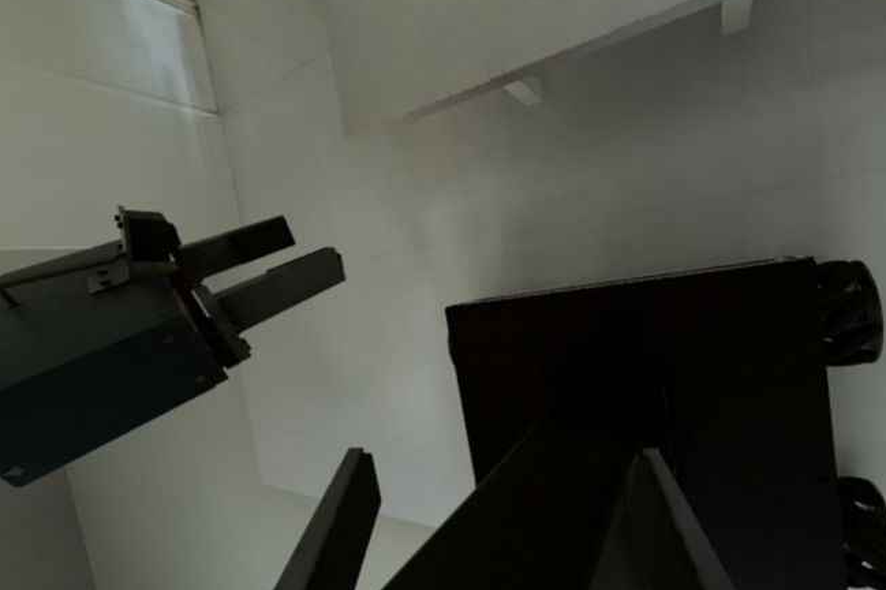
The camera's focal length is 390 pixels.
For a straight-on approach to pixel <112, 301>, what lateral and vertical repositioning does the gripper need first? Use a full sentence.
In its own frame, the gripper should go toward pixel <112, 301> by 19.7 cm left and 1.8 cm up.
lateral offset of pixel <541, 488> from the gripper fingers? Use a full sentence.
Relative to the jaws, the side-to-side position of pixel <541, 488> is 3.7 cm right.
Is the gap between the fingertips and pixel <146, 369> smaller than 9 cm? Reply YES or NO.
NO
